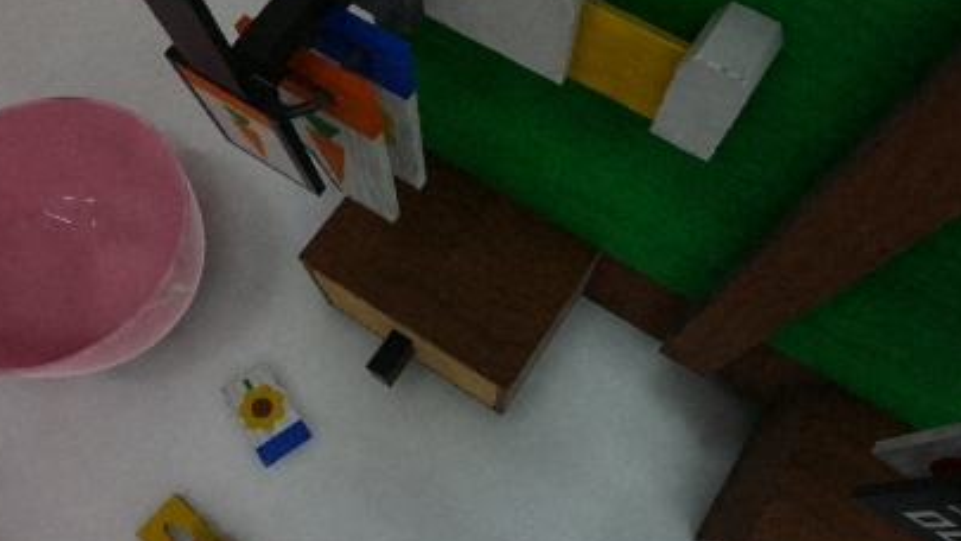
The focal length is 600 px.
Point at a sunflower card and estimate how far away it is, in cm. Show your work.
Position in the image: (266, 402)
Endpoints: (241, 375), (290, 453)
Size in pixels = sqrt((290 - 241)**2 + (453 - 375)**2) = 92 px
Physical size ~ 5.4 cm
Distance from the camera = focal length * physical size / size in pixels = 600 * 5.4 / 92 = 35.2 cm
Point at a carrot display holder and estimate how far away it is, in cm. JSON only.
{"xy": [198, 53], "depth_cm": 14.2}
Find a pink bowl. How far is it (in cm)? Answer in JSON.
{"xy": [91, 226], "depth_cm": 36.0}
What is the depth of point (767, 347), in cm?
27.8
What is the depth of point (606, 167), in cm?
23.2
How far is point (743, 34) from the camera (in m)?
0.145
